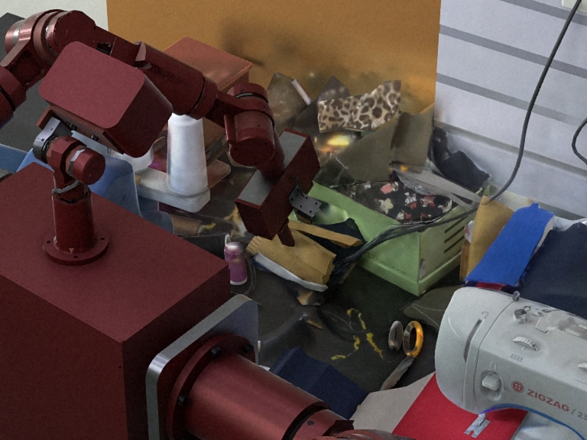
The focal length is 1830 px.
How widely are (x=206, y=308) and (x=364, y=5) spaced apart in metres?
1.05

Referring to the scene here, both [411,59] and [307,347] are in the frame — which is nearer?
[307,347]

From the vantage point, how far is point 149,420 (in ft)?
5.99

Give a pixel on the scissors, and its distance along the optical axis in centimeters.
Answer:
(406, 339), 258.4 centimeters

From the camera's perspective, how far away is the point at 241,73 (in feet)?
9.16

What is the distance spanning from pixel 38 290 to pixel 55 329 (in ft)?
0.14

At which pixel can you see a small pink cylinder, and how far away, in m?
(238, 271), 2.680 m

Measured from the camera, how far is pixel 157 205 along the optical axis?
261.8 centimetres

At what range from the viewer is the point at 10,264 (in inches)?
73.94

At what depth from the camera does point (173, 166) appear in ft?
8.31

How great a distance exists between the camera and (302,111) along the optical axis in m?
2.83

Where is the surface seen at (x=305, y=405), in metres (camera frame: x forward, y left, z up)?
(1.785, -0.012, -0.181)

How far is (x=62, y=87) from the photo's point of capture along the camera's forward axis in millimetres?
1829

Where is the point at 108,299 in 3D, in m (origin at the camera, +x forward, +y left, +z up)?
(1.834, 0.186, -0.080)

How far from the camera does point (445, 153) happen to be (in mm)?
2726

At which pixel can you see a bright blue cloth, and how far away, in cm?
[513, 258], 249.8 cm

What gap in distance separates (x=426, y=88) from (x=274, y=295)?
1.403 feet

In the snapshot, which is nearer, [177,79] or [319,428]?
[319,428]

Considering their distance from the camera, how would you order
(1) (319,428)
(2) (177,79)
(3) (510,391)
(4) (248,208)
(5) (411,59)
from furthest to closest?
(5) (411,59) > (4) (248,208) > (2) (177,79) > (3) (510,391) > (1) (319,428)

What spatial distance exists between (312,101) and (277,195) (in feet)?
0.91
